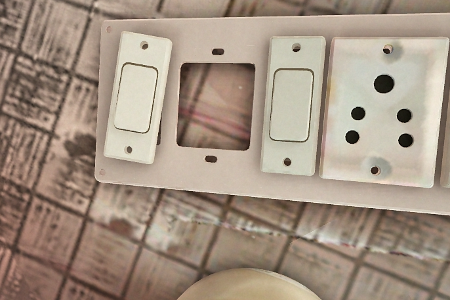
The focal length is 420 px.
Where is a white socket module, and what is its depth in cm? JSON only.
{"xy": [403, 96], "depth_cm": 16.2}
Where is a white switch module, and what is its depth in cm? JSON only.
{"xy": [293, 137], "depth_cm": 17.2}
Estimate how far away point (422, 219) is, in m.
0.189
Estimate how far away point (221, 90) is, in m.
0.204
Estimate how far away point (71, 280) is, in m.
0.226
